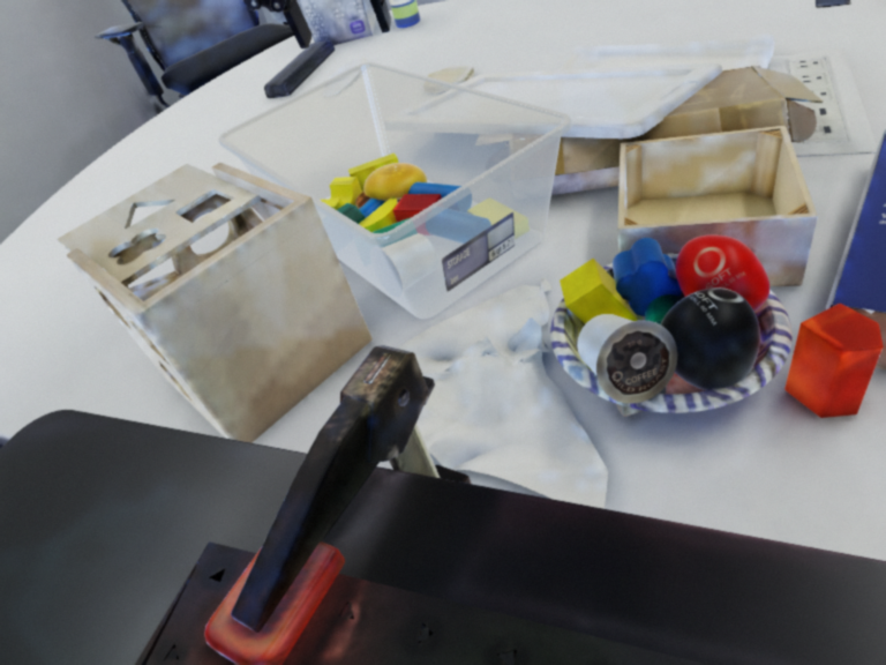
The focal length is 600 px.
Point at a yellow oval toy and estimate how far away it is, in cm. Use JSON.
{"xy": [404, 173], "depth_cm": 63.7}
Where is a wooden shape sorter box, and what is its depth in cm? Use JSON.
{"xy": [209, 335], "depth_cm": 40.3}
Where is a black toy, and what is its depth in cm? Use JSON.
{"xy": [723, 337], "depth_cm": 33.5}
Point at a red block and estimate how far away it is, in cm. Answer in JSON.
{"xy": [826, 371], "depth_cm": 34.5}
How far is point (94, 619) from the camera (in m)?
0.213
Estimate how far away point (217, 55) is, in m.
2.135
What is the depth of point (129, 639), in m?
0.204
